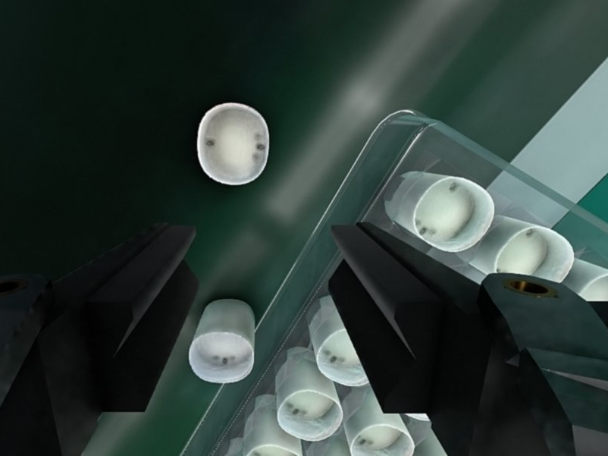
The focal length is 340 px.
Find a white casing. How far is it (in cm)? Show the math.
Location: (246, 139)
Endpoints: (233, 103), (233, 184)
Apparent span = 184 - 103 = 81 px
True span ≈ 3.1 cm
Distance = focal length * true span / apparent span = 340 * 3.1 / 81 = 13.0 cm
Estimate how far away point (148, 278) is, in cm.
6.4
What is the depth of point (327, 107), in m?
0.158
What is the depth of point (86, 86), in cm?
15.7
